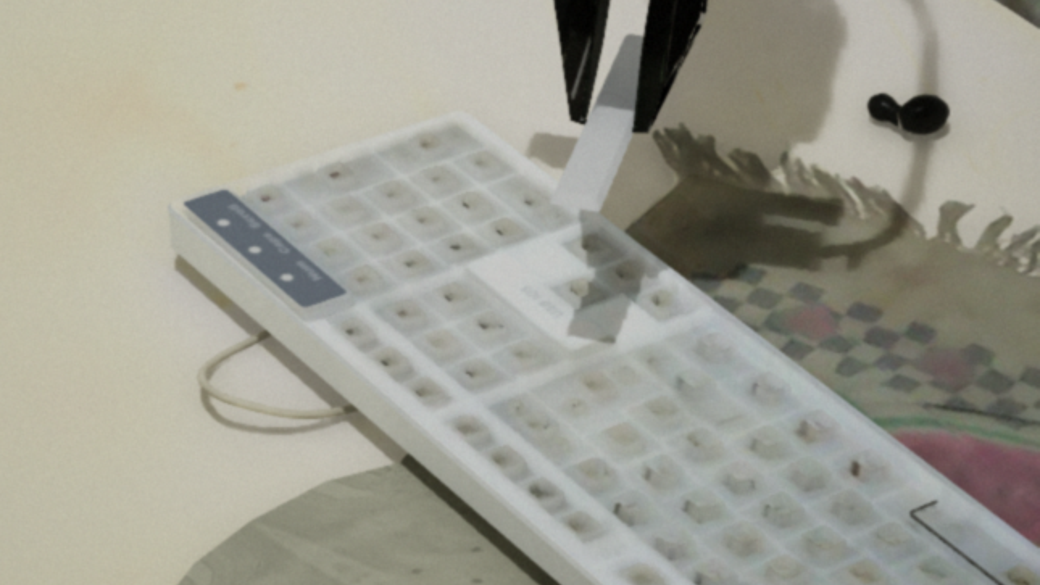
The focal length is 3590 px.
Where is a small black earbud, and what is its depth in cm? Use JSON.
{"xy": [929, 120], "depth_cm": 129.5}
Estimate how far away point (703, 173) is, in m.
1.282
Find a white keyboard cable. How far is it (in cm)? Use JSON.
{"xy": [242, 347], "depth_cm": 120.4}
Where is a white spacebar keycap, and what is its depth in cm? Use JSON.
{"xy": [582, 181], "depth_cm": 113.5}
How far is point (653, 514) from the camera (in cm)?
110.3
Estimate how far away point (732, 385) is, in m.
1.165
